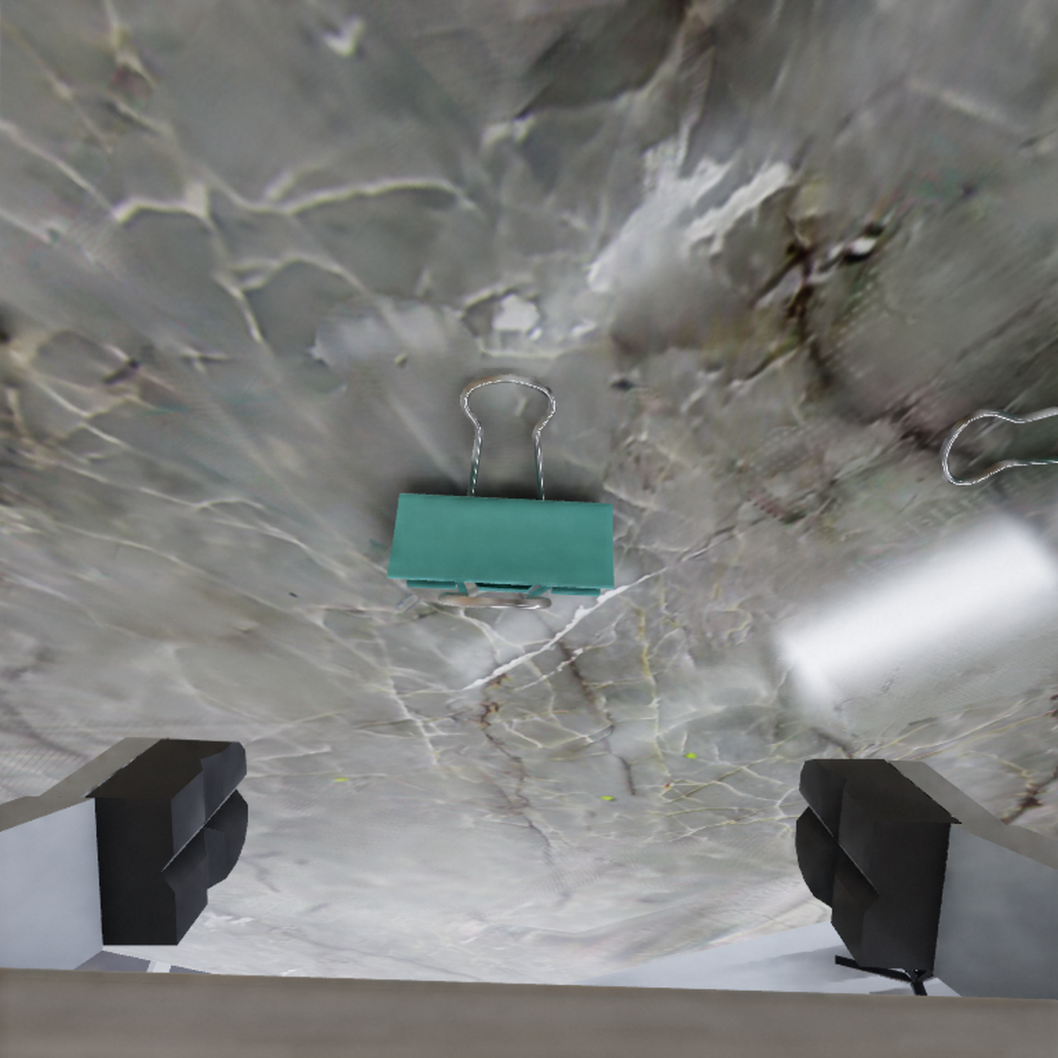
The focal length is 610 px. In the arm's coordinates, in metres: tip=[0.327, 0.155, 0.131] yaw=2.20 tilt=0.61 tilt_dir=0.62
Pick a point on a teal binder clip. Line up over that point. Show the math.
Teal binder clip: pixel (444, 559)
Where the gripper would land: (529, 603)
Offset right in the image ≈ -0.019 m
Offset up in the image ≈ -0.008 m (as if seen from straight overhead; perspective puts the point's pixel above the landing spot)
Image right, in the arm's axes = (cos(yaw), sin(yaw)) = (cos(2.20), sin(2.20)) = (-0.589, 0.808)
Image up, in the arm's axes = (-sin(yaw), cos(yaw)) = (-0.808, -0.589)
Move = offset right × image right + offset up × image up = -0.019 × (-0.589, 0.808) + (-0.008) × (-0.808, -0.589) = (0.018, -0.011) m
Target = tip + move = (0.327, 0.155) + (0.018, -0.011) = (0.345, 0.144) m
Length of the move = √(0.018² + (-0.011)²) = 0.021 m
Lined up to begin with (within 0.02 m)? 0.021 ≥ 0.02, so no
